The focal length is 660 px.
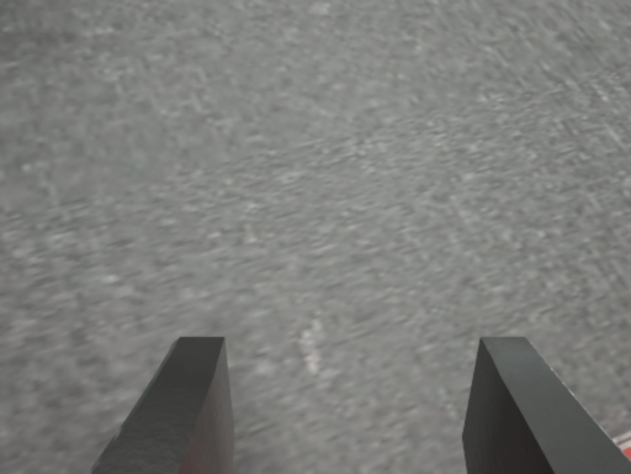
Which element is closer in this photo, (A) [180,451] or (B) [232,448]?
(A) [180,451]

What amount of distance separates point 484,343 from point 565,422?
0.67 inches

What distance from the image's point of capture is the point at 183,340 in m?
0.087

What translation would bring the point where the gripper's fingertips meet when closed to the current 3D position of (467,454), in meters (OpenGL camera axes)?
(0.017, -0.010, -0.002)

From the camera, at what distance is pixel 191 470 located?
2.75 inches

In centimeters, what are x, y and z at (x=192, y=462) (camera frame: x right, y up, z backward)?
(-1.3, -2.4, -7.0)

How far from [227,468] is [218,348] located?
0.018 m

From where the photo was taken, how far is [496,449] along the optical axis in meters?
0.081

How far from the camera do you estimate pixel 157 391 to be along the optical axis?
76 millimetres

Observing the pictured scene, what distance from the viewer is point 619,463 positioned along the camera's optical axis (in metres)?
0.065

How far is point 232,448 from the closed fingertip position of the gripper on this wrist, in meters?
0.019

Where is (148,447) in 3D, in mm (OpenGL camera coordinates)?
(-17, -21, -67)

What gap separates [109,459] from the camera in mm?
66

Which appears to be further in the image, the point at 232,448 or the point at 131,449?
the point at 232,448

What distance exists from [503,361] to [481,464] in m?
0.016

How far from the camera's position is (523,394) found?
0.075 m

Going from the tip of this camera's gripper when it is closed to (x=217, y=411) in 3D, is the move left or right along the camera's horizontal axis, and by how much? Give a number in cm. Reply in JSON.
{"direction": "left", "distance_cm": 1.7}

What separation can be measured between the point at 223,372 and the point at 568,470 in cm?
4.3

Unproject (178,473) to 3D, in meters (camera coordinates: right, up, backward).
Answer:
(-0.013, -0.023, -0.064)

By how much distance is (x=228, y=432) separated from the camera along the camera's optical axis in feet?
0.301

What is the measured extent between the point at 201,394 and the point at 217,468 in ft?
0.045

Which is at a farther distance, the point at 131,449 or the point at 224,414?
the point at 224,414

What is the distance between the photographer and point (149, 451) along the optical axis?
0.220 ft

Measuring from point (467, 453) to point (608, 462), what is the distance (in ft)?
0.104
